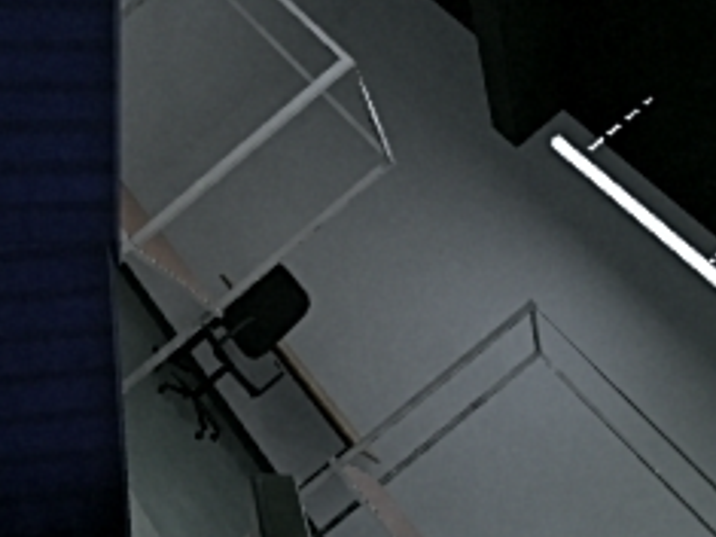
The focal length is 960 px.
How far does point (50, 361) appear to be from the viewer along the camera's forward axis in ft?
0.528

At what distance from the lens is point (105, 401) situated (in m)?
0.165

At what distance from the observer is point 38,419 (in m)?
0.161

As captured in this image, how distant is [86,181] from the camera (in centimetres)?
15.8

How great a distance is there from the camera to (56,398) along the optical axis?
16.2cm
